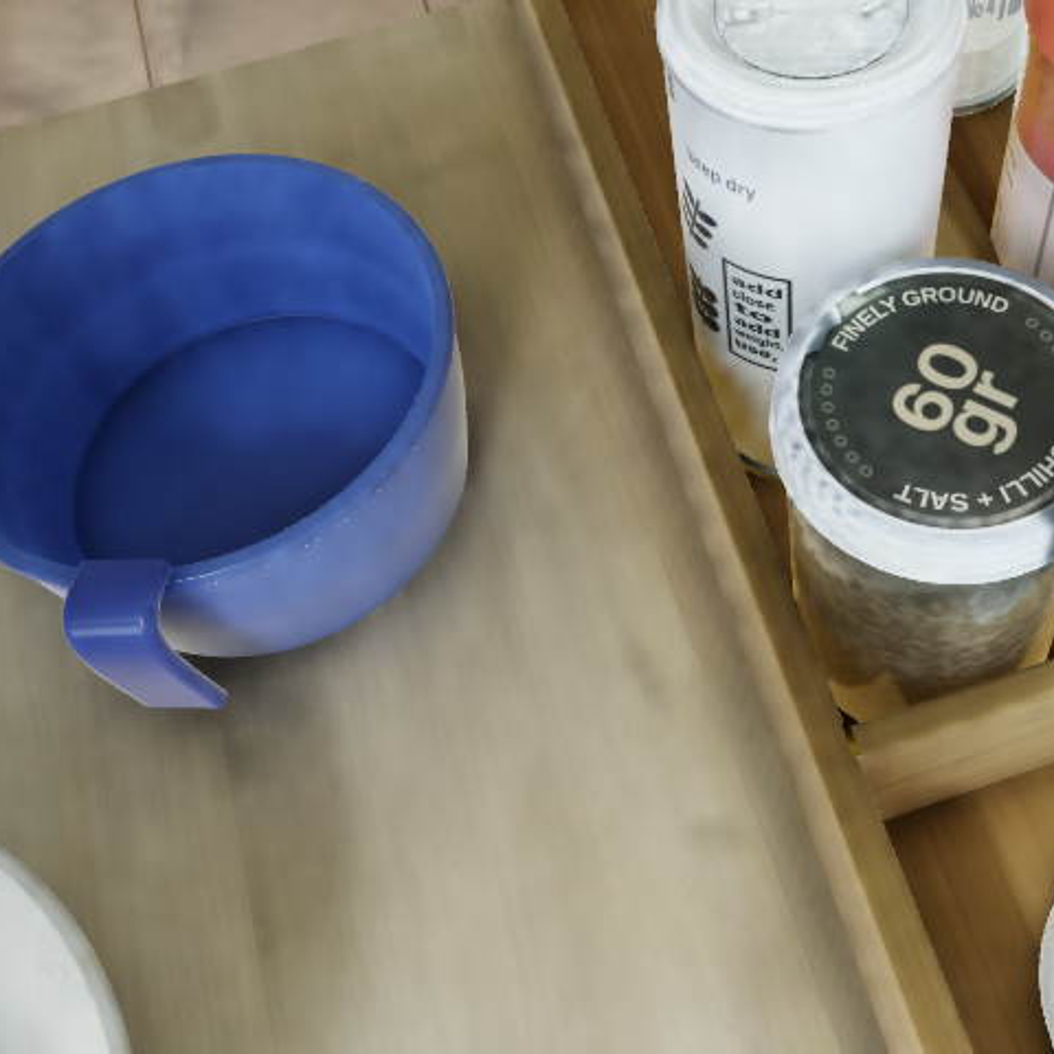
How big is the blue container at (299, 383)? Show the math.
True size ≈ 10.4 cm
Edge pixels: (34, 579), (413, 219)
Size in the image = √((413 - 34)² + (579 - 219)²) = 523 px
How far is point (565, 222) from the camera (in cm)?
35.0
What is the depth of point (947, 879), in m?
0.254
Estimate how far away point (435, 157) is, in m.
0.364
